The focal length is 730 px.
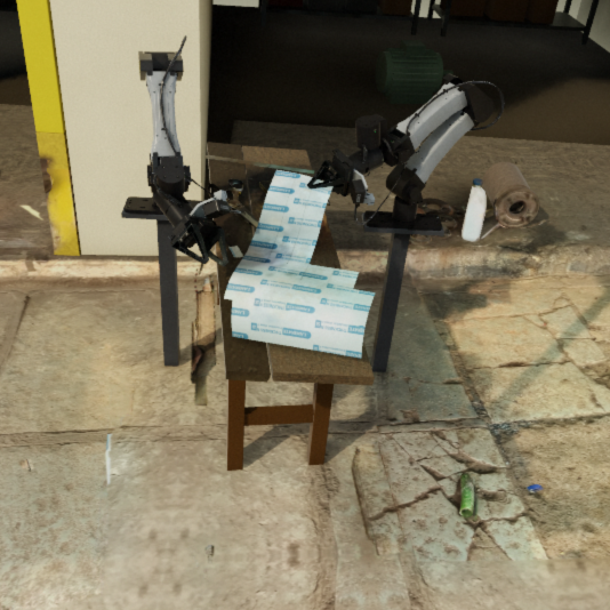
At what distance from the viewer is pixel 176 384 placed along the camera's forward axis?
2.12 m

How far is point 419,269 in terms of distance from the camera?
260.9 centimetres

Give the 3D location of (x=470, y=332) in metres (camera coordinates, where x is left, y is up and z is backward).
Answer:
(-0.542, -0.092, -2.396)

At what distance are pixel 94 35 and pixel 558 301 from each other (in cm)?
172.8

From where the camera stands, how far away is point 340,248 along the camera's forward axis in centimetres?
254.8

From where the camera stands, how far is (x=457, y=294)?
257.2cm

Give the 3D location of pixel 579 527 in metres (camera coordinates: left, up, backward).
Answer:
(-0.672, -0.543, -1.778)

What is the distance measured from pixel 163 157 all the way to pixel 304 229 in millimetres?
340

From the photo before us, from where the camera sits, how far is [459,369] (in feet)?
7.35

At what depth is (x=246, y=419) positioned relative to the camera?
178.5cm

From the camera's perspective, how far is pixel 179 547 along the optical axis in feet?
5.51

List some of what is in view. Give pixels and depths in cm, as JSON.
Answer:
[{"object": "white plastic bottle", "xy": [473, 226], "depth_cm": 258.8}]

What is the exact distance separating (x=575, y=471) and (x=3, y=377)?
1.60 meters

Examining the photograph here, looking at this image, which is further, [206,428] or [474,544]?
[206,428]

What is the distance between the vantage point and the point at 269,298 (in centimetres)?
147.1

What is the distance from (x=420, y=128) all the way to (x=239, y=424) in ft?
2.74

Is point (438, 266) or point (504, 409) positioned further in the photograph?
point (438, 266)

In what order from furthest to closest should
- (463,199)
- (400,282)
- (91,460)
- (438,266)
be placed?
(463,199)
(438,266)
(400,282)
(91,460)
